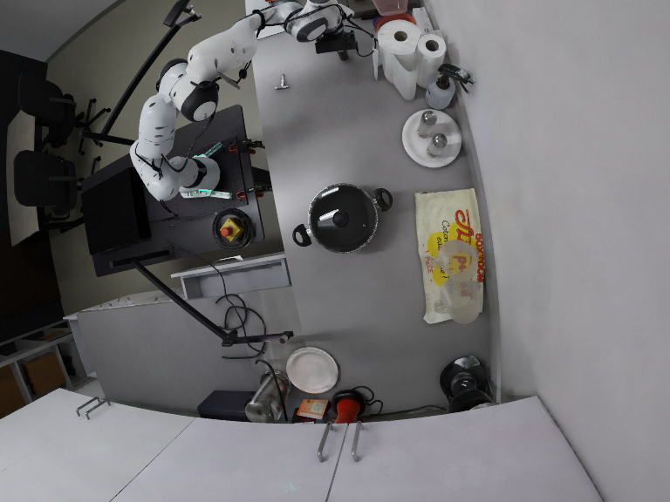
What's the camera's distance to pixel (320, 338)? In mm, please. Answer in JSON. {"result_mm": 1274}
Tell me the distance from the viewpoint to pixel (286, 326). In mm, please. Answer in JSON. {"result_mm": 1297}
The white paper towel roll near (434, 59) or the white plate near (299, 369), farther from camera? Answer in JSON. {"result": "white plate"}
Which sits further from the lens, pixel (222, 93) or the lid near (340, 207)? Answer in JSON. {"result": "pixel (222, 93)"}
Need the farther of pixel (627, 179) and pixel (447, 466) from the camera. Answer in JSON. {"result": "pixel (447, 466)"}
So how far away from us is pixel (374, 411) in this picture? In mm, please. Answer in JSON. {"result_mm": 1273}
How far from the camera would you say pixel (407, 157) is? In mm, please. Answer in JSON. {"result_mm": 1115}
